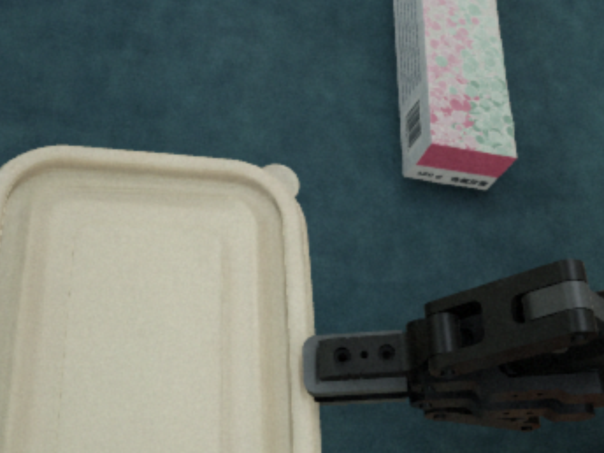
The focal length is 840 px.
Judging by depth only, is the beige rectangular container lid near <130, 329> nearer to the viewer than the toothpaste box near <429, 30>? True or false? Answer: true
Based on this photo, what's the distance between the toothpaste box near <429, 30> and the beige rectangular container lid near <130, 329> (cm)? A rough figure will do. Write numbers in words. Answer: thirty-two centimetres
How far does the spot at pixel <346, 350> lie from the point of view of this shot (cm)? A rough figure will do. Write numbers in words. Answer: thirty centimetres
